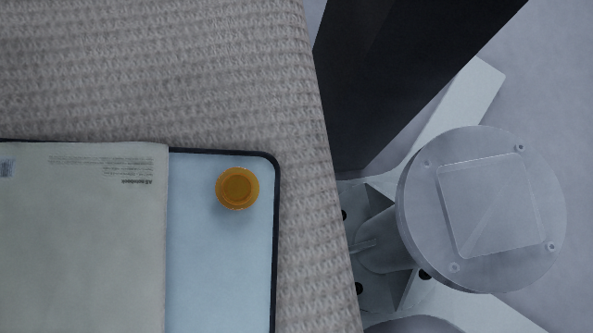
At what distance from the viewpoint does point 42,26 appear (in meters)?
0.378

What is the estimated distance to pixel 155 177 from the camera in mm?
348

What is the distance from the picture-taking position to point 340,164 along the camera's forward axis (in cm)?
105.2

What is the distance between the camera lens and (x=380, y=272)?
3.340 ft

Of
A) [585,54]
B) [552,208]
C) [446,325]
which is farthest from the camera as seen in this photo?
[585,54]

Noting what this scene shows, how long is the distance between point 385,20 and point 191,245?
28.8 cm

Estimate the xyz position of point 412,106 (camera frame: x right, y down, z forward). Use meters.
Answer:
(0.172, -0.088, 0.759)

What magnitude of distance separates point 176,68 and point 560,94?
1.131 metres

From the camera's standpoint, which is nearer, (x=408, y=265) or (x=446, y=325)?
(x=408, y=265)

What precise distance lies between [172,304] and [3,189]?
0.438 feet

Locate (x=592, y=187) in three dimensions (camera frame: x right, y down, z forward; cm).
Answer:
(68.5, 4.8, 119.0)

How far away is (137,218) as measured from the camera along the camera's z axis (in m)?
0.340

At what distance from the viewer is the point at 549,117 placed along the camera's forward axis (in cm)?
122.4

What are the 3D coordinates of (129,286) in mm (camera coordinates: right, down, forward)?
(-107, 77, 329)

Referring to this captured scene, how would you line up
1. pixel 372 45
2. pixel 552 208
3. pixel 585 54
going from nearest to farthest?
pixel 372 45 < pixel 552 208 < pixel 585 54

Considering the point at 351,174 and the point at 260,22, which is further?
the point at 351,174

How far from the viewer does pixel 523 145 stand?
2.084 feet

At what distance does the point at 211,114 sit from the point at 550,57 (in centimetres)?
114.8

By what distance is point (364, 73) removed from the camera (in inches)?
24.00

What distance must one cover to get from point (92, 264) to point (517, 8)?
449 millimetres

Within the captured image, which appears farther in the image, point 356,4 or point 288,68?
point 356,4

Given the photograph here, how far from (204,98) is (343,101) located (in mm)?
342

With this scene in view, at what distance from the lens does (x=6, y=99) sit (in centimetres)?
36.1
